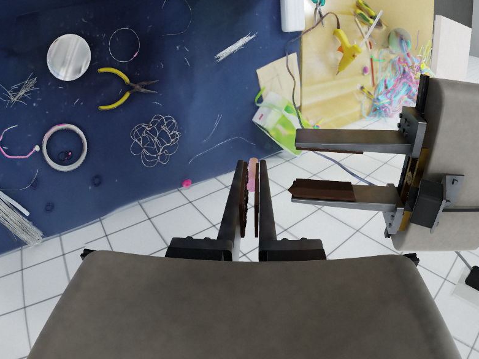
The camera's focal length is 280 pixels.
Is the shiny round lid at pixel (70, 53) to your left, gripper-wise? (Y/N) Y
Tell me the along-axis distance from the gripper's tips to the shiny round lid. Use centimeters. 23.8 cm
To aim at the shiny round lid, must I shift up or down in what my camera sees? up
